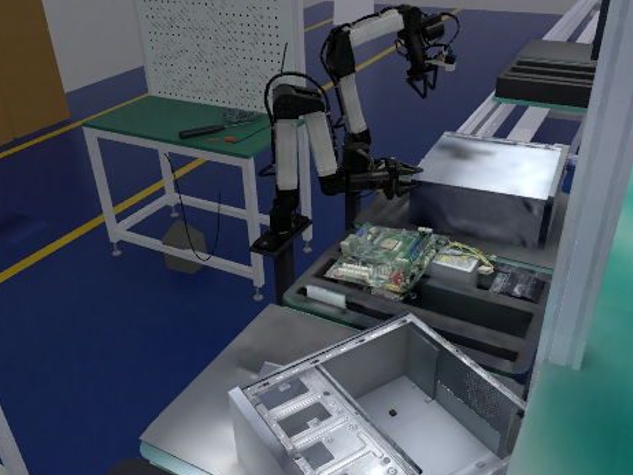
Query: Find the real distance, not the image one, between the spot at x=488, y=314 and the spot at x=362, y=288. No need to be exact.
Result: Roughly 0.3 m.
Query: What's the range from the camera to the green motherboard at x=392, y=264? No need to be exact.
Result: Roughly 1.5 m.
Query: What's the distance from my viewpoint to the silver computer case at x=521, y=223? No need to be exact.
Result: Roughly 1.6 m.
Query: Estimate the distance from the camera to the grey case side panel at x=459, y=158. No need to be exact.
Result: Roughly 1.7 m.
